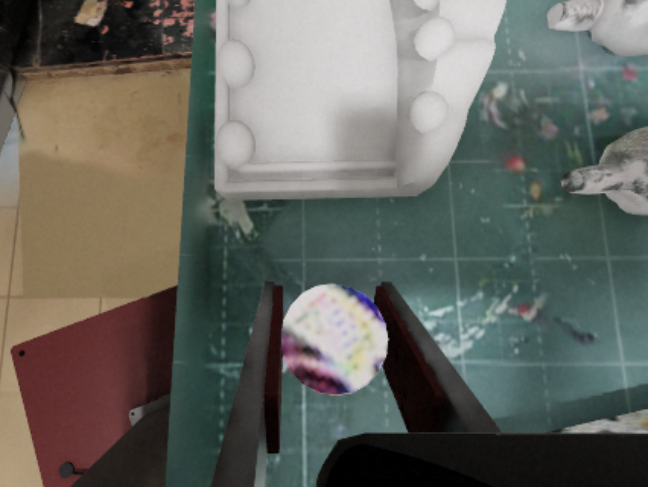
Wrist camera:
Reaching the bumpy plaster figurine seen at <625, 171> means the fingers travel 14.2 cm right, 4.3 cm up and 4.5 cm forward.
